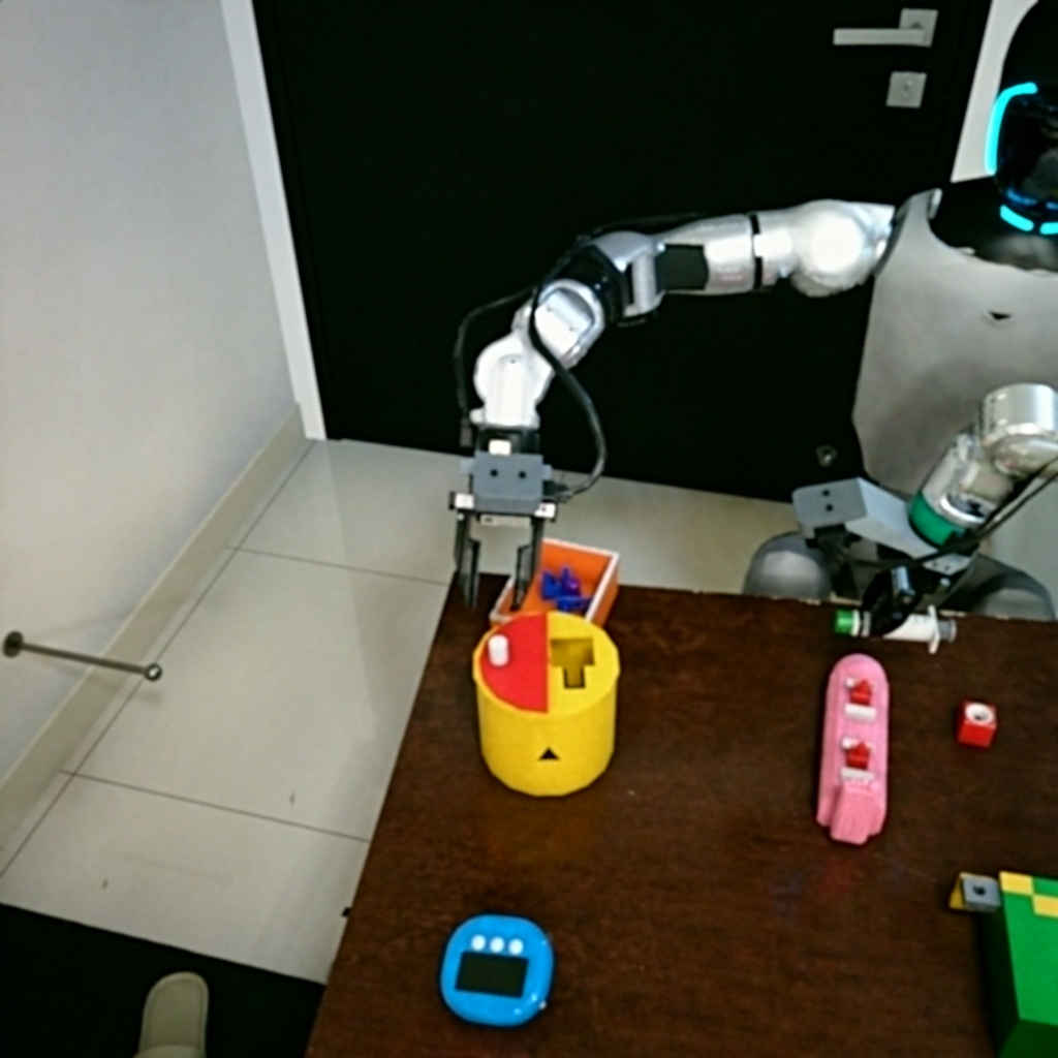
Prompt: Please work out how wide the blue rounded block at 506,988 is. (in metres)
Response: It's about 0.076 m across.

Prompt: Depth of the syringe at 929,633 from the viewer (metres)?
Response: The camera is 0.916 m from the syringe at 929,633.

